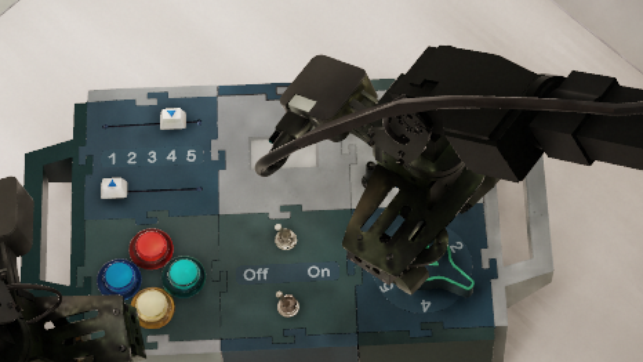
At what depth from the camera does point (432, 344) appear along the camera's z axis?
1.44m

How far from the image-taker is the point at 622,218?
1.57 m

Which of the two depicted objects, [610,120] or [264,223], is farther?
[264,223]

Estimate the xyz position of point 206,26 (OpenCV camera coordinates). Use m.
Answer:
(-0.097, -0.130, 1.658)

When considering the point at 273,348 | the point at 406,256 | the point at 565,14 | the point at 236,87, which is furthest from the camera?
the point at 565,14

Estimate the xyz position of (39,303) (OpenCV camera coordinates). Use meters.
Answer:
(-0.183, 0.079, 1.278)

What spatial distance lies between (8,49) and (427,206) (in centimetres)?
50.3

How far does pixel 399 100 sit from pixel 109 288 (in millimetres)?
379

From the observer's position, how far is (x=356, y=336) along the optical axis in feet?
4.71

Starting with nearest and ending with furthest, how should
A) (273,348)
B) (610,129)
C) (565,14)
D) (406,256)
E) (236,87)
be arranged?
(610,129)
(406,256)
(273,348)
(236,87)
(565,14)

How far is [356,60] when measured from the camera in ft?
5.38

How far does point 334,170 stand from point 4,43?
0.34 metres

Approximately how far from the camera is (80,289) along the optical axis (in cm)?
145.9

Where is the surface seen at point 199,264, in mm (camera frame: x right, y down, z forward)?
(-91, 62, 1461)

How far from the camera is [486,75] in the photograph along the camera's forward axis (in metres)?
1.16

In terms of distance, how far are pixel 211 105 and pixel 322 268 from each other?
163 mm

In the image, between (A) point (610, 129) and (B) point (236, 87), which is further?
(B) point (236, 87)

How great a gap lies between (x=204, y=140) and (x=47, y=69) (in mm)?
202

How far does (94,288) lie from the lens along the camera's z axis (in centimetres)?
146.0

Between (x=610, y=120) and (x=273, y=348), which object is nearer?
(x=610, y=120)

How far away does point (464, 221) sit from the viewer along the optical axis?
58.04 inches

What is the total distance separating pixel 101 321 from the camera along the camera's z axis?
1263mm

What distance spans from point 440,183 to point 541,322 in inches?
11.19
